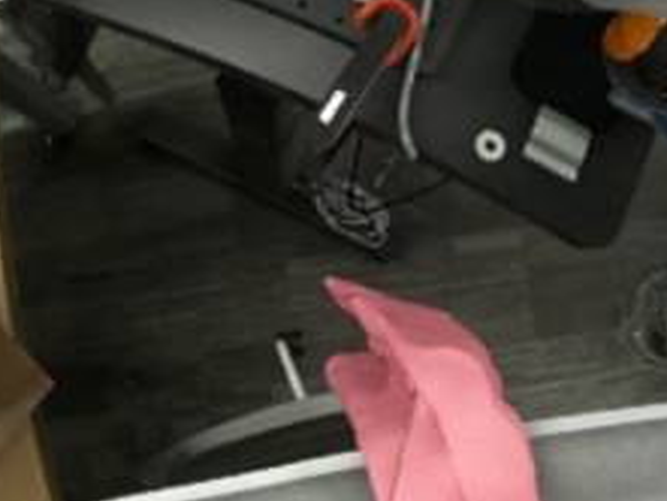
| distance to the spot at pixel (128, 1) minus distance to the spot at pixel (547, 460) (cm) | 13 |
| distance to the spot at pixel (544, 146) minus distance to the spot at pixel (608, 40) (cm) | 8 |
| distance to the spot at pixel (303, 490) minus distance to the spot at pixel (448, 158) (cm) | -14 |
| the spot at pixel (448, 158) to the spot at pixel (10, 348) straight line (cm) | 43 |
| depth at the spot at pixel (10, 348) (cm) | 53 |
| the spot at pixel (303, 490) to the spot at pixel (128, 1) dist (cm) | 32 |
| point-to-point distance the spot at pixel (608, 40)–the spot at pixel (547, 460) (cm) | 22 |
